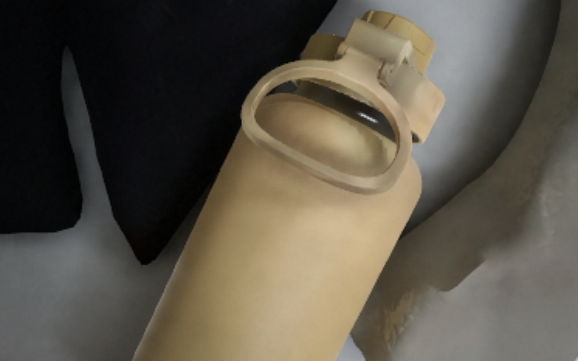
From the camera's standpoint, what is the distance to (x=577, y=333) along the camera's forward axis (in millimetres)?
237

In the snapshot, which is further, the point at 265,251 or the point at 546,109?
the point at 546,109

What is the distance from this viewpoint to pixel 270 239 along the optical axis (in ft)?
0.670

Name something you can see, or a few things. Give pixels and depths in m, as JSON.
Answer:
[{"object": "yellow water bottle", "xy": [268, 268], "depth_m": 0.205}]

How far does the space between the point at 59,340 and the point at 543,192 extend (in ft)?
0.947

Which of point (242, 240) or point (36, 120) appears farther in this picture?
point (36, 120)

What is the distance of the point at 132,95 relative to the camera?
8.91 inches

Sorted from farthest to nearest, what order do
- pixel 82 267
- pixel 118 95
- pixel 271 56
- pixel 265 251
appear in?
pixel 82 267 > pixel 271 56 > pixel 118 95 > pixel 265 251

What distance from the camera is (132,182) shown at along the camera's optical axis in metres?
0.246

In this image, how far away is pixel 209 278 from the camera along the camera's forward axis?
0.214 meters

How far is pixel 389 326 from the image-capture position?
0.254 metres

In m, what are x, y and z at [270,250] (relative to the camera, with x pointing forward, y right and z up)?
(0.204, -0.007, -0.028)

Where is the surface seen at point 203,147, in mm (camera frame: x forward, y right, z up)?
(258, -43, 16)

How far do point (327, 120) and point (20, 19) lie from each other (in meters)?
0.172

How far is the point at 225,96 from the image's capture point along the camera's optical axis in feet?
0.817

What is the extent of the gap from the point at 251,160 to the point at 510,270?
132 millimetres

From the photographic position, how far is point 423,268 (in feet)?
0.838
